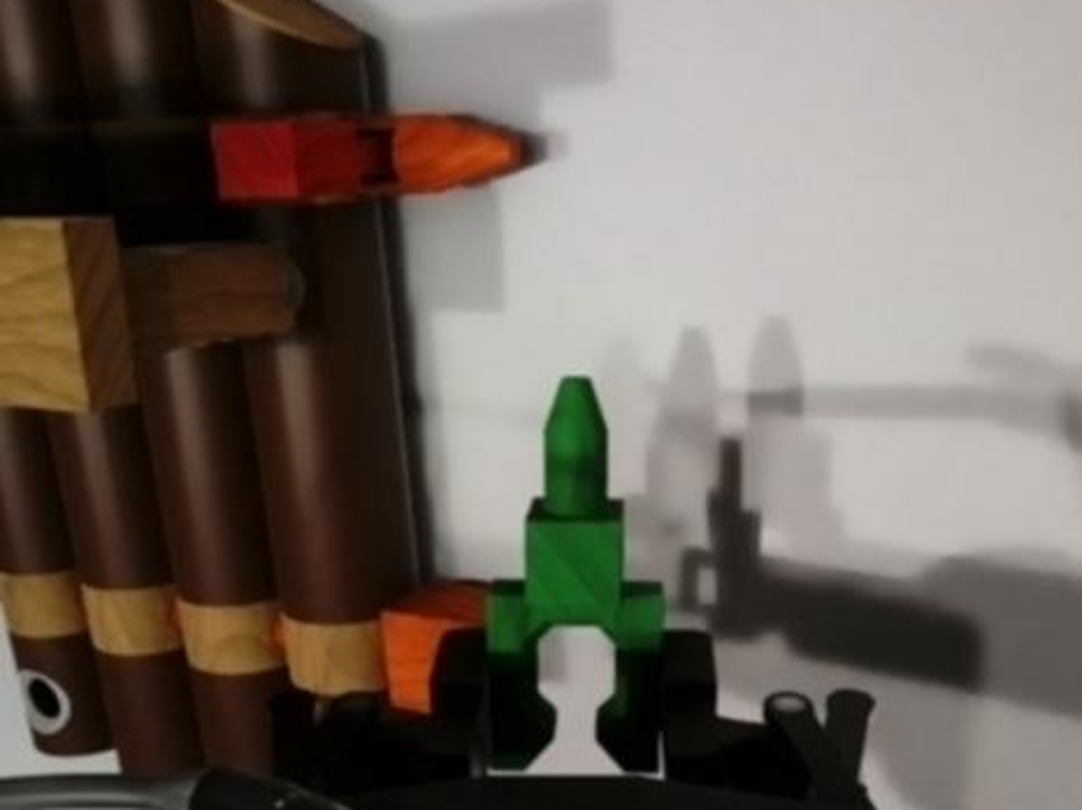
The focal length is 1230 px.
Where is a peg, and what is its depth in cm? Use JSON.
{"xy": [444, 154], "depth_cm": 21.9}
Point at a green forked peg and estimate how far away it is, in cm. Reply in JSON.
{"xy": [560, 539], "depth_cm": 18.7}
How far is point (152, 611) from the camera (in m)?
0.283
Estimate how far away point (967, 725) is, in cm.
23.2
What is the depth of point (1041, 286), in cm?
20.1
